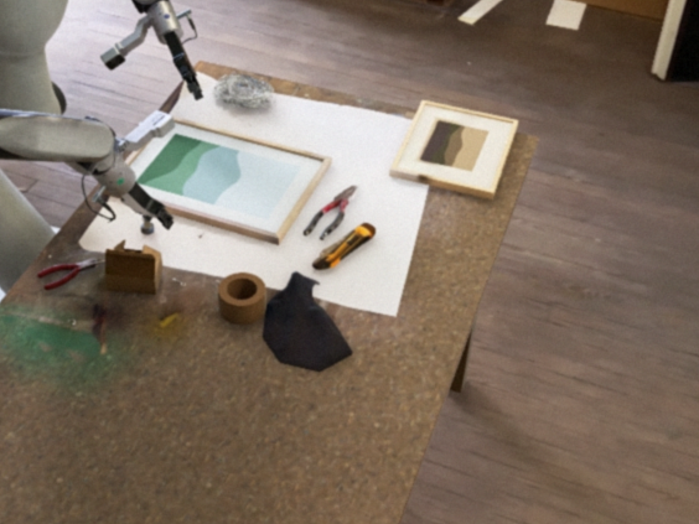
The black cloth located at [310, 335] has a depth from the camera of 1.91m.
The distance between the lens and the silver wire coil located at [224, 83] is 2.47m.
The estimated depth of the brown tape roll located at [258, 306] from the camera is 1.92m.
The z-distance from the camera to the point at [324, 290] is 2.01m.
